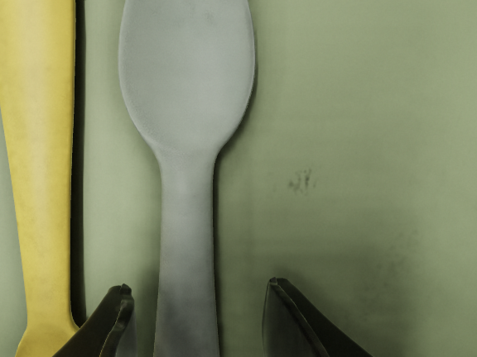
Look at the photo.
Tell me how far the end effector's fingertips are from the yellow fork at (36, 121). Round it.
6 centimetres
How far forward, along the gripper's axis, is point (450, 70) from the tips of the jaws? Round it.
3 centimetres
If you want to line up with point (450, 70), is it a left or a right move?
right
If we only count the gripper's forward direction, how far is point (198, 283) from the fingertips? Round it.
1 centimetre
